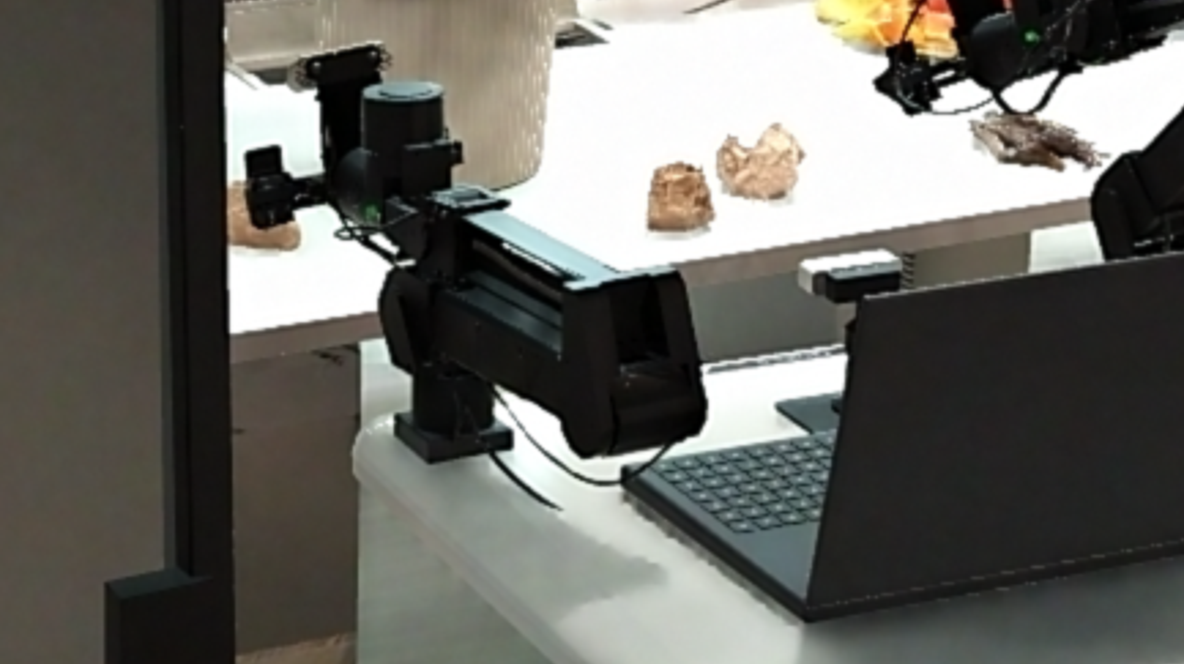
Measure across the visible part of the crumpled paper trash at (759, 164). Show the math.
True size ~ 8.0 cm
Endpoints: (716, 174), (806, 154)
Size in the image = sqrt((806 - 716)**2 + (174 - 154)**2) = 92 px
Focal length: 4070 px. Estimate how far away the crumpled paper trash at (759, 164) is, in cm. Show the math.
Depth = focal length * true size / size in the image = 4070 * 8.0 / 92 = 353.9 cm
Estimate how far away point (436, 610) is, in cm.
438.7
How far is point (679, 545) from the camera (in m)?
2.776
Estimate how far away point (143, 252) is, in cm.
165.6
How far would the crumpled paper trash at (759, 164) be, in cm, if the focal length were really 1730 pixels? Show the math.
Depth = focal length * true size / size in the image = 1730 * 8.0 / 92 = 150.4 cm
